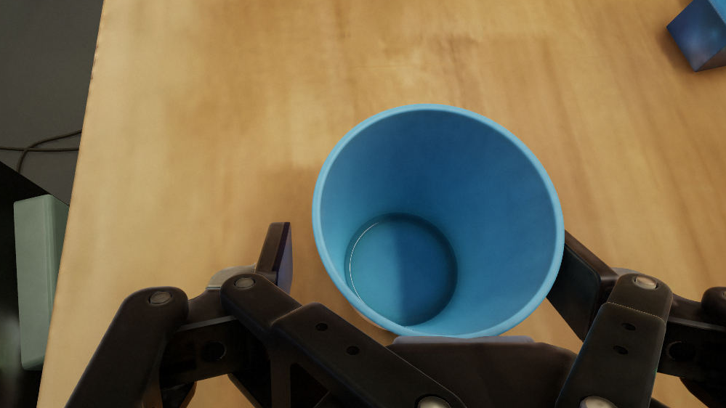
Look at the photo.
farther from camera (the blue cube at pixel x=720, y=27 vs the blue cup at pixel x=451, y=212): The blue cube.
viewer distance to pixel x=62, y=147: 103 centimetres.
nearest to cam (pixel x=85, y=27|pixel x=316, y=36): Pixel x=316, y=36.
pixel x=679, y=230 distance from lens: 24 centimetres.
pixel x=33, y=210 depth: 56 centimetres.
spatial distance pixel x=679, y=230 to the blue cube at pixel x=720, y=27: 12 centimetres.
pixel x=264, y=220 or pixel x=296, y=360 in front: Pixel x=296, y=360.
pixel x=264, y=220 → the blue cup at pixel x=451, y=212 length: 9 centimetres.
